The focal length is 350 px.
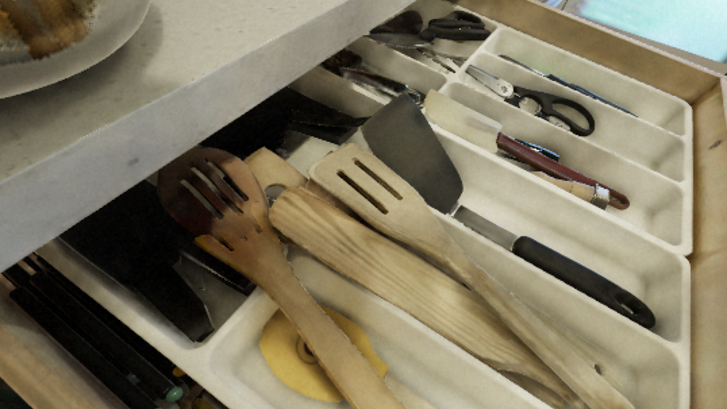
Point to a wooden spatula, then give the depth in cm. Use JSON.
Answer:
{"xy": [430, 292], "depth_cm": 24.4}

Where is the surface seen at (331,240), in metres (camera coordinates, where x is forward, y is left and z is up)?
(0.243, 0.020, -0.025)

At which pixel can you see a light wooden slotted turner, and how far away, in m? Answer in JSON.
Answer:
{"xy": [587, 384], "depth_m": 0.226}

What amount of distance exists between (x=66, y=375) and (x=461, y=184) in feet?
1.030

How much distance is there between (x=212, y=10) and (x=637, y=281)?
41.5 centimetres

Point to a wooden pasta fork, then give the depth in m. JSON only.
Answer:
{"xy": [338, 358], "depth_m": 0.223}

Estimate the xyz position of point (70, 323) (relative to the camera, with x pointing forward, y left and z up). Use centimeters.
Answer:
(22.8, 17.9, -7.3)

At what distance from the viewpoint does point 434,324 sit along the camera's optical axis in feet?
0.771

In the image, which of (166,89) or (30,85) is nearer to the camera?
(30,85)

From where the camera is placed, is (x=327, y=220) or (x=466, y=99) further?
(x=466, y=99)

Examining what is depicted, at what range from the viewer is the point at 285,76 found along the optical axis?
239 millimetres

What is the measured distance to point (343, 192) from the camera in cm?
26.2

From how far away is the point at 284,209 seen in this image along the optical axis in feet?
0.807

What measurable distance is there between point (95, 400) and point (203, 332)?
0.079 metres

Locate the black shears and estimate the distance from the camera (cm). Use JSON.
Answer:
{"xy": [468, 24], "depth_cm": 48.9}

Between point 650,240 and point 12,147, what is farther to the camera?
point 650,240

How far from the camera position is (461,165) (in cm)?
35.1

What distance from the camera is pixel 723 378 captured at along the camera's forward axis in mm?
201

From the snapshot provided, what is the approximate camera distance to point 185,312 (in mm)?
249

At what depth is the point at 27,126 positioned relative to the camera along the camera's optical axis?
15.2 cm

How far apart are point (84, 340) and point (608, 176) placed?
476 millimetres
